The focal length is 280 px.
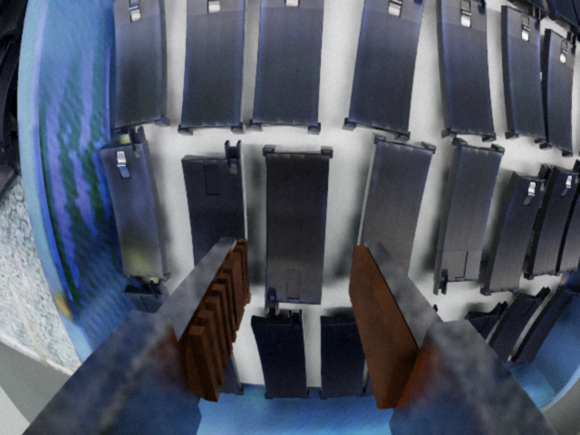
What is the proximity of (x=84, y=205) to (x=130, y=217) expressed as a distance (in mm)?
18

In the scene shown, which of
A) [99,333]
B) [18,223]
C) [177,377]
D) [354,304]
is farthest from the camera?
[18,223]

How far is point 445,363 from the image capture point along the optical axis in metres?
0.03

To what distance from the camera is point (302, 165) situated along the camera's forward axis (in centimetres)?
8.3

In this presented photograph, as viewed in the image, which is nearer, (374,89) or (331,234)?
(374,89)

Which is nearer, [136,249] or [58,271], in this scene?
[58,271]

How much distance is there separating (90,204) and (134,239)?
0.02 metres

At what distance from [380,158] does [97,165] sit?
9.9cm

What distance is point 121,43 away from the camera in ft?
0.24

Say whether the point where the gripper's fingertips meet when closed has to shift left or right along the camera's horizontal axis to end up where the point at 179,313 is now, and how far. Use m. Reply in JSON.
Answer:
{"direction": "left", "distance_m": 0.020}

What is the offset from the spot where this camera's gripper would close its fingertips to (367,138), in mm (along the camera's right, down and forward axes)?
(23, -39, 15)

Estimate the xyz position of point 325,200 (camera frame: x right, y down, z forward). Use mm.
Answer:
(11, -5, 87)

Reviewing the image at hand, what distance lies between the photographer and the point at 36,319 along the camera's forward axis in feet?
0.43

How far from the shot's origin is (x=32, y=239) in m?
0.11

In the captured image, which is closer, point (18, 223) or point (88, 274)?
point (88, 274)

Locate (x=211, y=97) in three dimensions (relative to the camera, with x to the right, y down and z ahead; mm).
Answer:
(-24, -37, 78)

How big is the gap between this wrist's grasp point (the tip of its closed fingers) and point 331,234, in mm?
29

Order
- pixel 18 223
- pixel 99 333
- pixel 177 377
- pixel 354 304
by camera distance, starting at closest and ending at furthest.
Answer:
1. pixel 177 377
2. pixel 354 304
3. pixel 99 333
4. pixel 18 223

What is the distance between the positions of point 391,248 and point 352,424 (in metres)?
0.09

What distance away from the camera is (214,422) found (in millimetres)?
111

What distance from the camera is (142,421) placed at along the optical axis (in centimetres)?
2.1

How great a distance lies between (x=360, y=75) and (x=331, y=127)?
0.02 metres

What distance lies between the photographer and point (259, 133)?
0.288ft

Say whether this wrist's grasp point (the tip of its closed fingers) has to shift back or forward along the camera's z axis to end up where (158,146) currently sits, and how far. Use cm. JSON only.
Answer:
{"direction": "forward", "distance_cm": 1.8}

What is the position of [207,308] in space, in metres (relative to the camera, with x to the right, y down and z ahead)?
(-0.013, 0.015, 0.043)

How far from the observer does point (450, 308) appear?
0.346 feet

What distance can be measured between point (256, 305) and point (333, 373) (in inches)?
1.86
